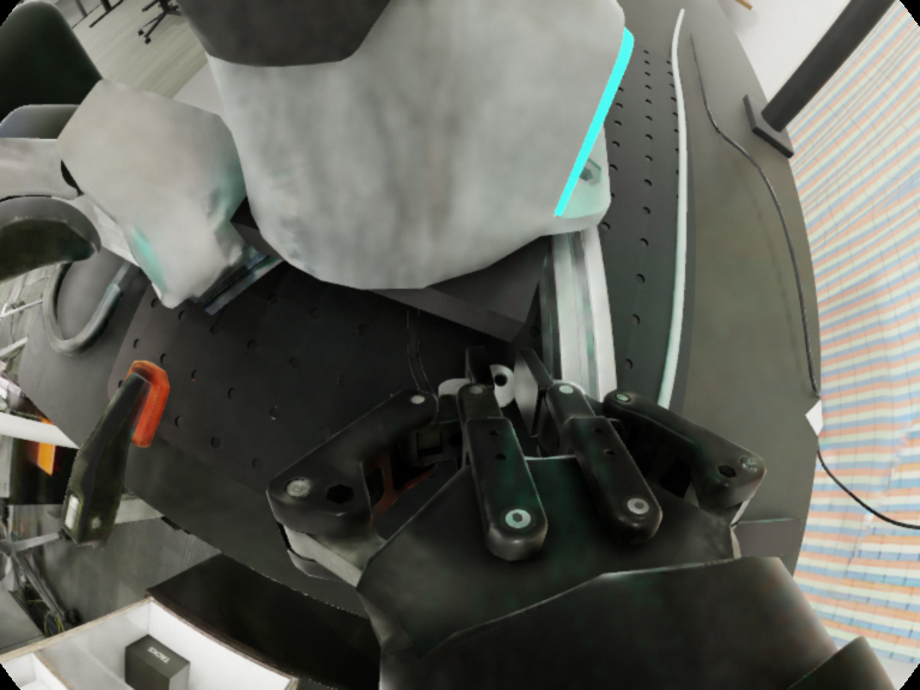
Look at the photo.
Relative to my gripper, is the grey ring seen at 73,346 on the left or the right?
left
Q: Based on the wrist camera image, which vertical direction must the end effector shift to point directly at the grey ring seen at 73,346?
up
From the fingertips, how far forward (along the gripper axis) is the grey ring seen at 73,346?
0.012 metres
